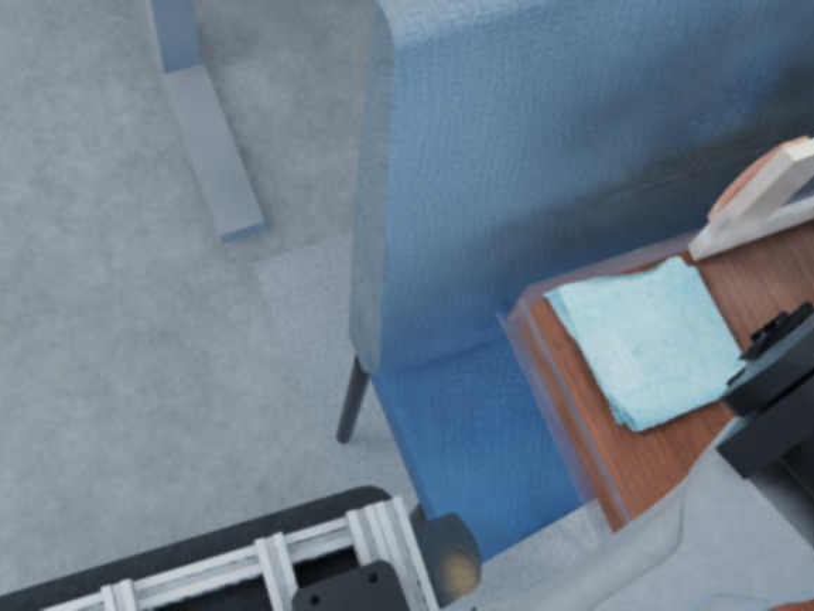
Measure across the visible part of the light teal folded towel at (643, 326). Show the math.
Real size ~ 10.9 cm
Edges: (616, 276), (689, 411)
Size in pixels = sqrt((689 - 616)**2 + (411 - 276)**2) = 153 px
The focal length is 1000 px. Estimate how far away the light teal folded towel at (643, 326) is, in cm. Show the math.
Distance = focal length * real size / size in pixels = 1000 * 10.9 / 153 = 71.2 cm
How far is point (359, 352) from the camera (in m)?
0.981
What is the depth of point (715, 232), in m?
0.709
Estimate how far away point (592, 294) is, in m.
0.728
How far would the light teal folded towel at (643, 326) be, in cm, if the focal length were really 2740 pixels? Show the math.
Distance = focal length * real size / size in pixels = 2740 * 10.9 / 153 = 195.2 cm
